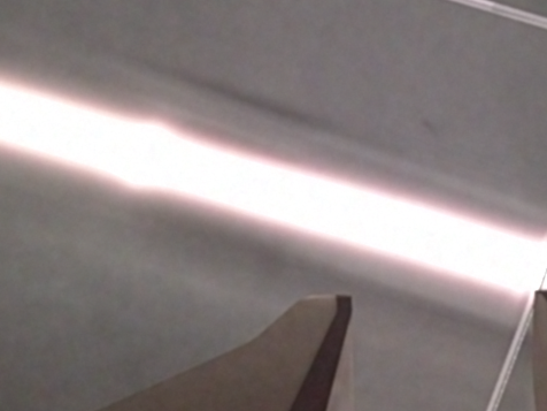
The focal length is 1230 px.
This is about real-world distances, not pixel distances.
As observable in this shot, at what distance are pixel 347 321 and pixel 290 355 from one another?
0.014m

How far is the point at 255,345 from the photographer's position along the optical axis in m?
0.110

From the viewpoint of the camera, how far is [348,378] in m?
0.117

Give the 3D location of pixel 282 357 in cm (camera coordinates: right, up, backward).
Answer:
(0.1, -1.3, -10.5)

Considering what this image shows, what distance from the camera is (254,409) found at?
8.9cm

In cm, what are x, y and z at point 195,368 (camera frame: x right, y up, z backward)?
(-0.6, -1.3, -10.2)

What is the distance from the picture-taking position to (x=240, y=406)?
0.295 feet

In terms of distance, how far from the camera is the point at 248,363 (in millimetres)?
104

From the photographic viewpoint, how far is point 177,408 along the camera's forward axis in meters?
0.090

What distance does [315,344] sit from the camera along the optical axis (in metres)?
0.110

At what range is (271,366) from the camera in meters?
0.102

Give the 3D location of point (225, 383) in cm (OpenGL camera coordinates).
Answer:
(-0.4, -1.4, -9.7)

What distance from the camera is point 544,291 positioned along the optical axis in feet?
0.439
